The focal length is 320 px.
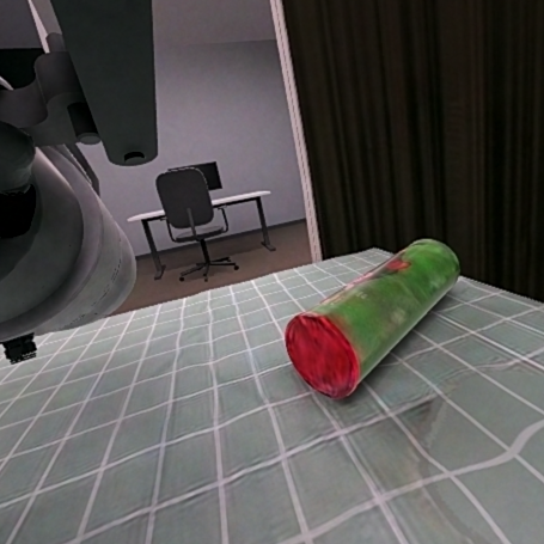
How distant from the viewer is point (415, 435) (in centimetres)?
18.8

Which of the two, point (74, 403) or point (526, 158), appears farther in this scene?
point (526, 158)

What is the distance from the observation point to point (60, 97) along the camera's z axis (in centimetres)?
6.8

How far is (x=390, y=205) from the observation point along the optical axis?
0.588 meters

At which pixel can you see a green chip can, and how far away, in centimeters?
(370, 332), 22.2 centimeters

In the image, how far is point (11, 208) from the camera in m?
0.098

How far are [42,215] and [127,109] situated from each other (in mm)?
52

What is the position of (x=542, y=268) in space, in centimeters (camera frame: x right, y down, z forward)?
(53.5, -0.9, 56.9)

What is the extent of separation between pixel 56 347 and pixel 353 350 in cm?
42.4

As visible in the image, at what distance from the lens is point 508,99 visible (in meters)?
0.495

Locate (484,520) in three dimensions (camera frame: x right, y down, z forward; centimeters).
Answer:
(9.7, 11.2, 13.8)

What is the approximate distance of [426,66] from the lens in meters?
0.505

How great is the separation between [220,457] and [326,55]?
0.607 meters

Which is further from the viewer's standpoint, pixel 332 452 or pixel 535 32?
pixel 535 32

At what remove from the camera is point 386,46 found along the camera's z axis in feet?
1.667

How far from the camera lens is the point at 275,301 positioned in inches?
17.44

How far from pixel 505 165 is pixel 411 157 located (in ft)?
0.552

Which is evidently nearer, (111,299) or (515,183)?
(111,299)
